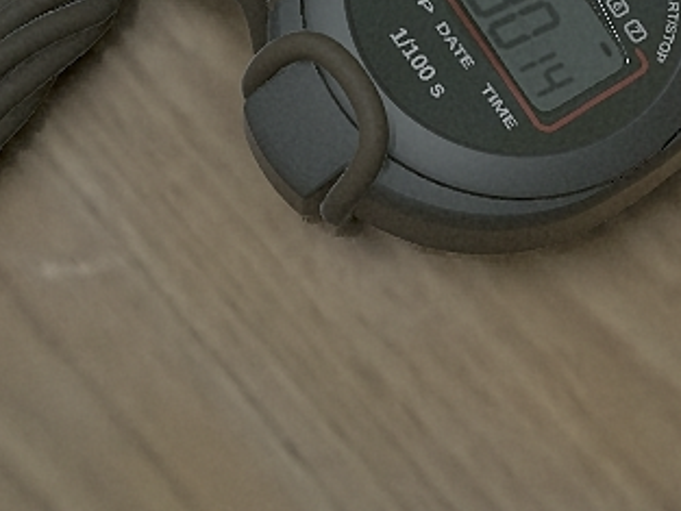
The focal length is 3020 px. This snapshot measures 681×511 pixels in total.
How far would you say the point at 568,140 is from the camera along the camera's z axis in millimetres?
386

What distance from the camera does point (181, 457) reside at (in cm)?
39.1

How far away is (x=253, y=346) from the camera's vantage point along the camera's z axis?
1.298 ft

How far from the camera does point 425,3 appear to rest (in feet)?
1.279

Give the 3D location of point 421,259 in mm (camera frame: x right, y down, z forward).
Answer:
(11, 1, 400)

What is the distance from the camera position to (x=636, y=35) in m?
0.390

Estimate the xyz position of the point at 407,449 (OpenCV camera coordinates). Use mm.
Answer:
(9, 25, 393)

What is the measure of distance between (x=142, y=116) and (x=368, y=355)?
44mm

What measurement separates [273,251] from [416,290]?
0.064ft

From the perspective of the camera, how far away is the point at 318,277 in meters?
0.399

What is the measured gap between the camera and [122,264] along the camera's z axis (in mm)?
398

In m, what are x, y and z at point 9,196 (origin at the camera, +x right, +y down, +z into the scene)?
(-0.043, -0.008, 0.400)

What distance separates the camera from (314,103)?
388 mm

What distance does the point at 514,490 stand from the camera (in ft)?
1.286

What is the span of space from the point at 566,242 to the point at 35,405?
73 mm
